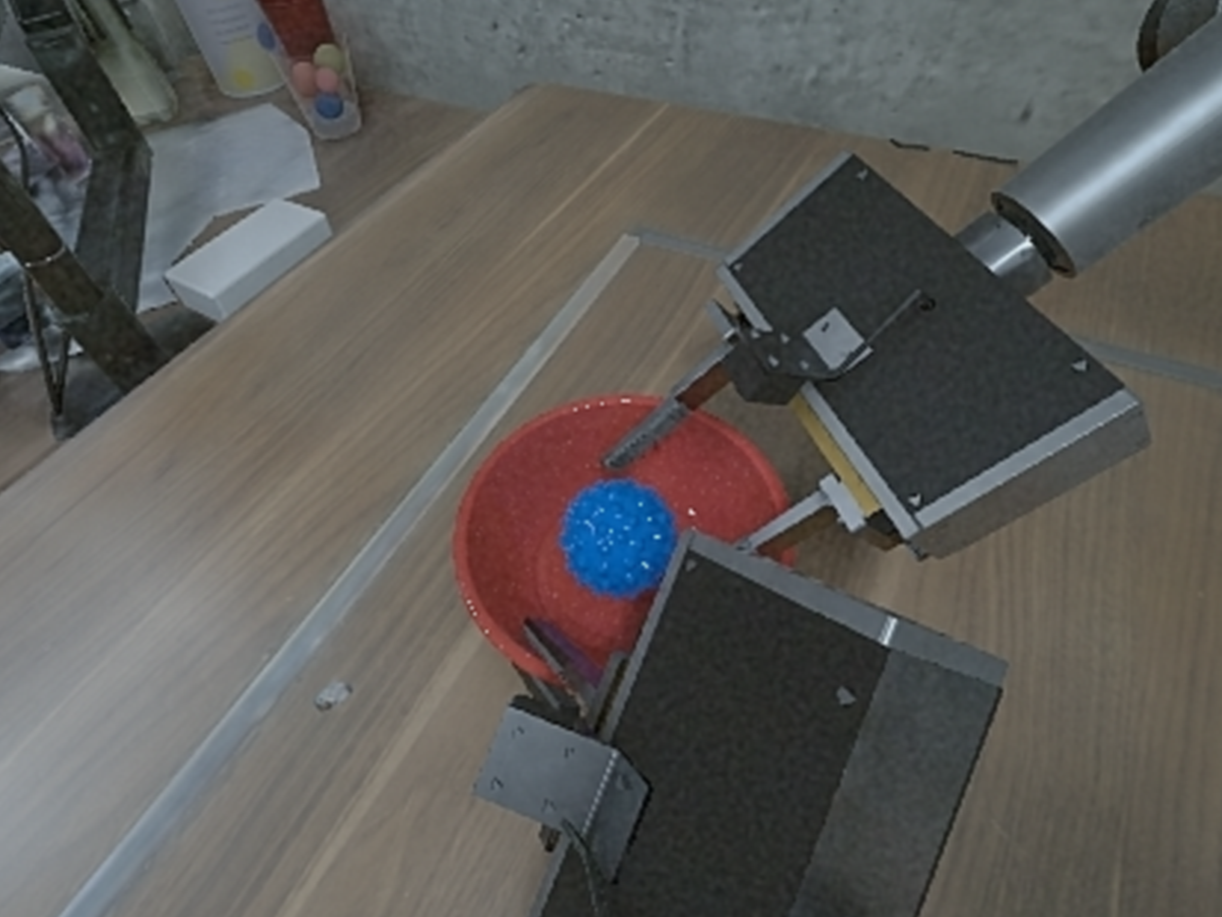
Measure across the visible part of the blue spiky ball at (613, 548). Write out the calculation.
Actual span ≈ 5.8 cm
Edges: (596, 594), (637, 485)
Span in pixels = √((637 - 596)² + (594 - 485)²) = 116 px
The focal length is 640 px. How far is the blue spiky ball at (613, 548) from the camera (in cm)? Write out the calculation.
Distance from the camera = focal length × actual span / span in pixels = 640 × 5.8 / 116 = 32.0 cm
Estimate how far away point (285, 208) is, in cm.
64.3
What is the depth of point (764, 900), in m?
0.130
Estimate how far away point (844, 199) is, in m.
0.276
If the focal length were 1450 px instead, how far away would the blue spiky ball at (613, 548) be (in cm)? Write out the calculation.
Distance from the camera = focal length × actual span / span in pixels = 1450 × 5.8 / 116 = 72.5 cm
